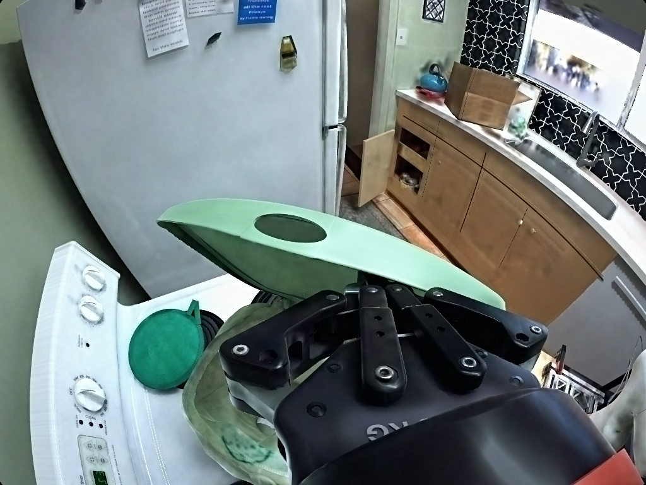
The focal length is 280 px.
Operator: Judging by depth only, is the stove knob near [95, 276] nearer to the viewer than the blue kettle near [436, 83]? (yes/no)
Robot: yes
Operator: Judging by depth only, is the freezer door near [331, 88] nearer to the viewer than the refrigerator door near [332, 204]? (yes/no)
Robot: yes
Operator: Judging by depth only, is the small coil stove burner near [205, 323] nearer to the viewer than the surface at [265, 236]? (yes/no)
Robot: no
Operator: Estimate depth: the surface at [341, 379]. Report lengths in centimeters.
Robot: approx. 7.2 cm
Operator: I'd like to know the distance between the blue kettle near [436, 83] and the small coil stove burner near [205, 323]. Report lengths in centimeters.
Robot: approx. 184.9 cm
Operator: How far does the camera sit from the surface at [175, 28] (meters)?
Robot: approx. 0.392 m
